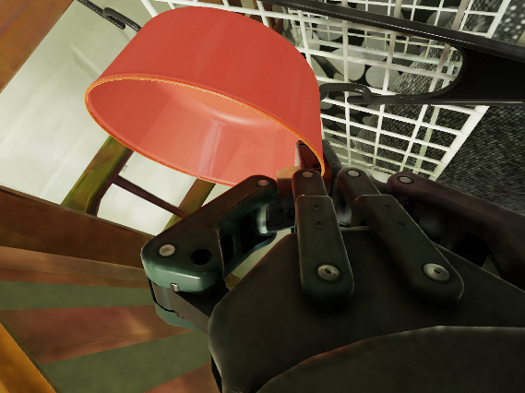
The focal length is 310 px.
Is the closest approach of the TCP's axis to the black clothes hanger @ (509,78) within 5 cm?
No.
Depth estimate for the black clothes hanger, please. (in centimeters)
15.3 cm from the camera.
